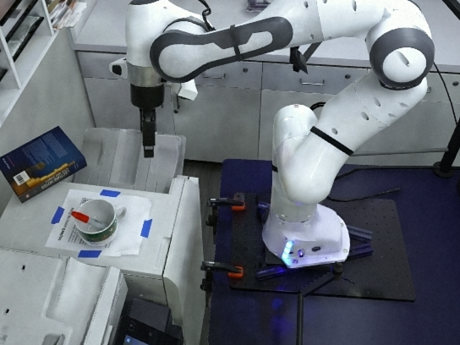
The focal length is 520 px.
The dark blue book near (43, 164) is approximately 0.24 meters in width.
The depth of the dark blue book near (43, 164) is 1.69 meters.
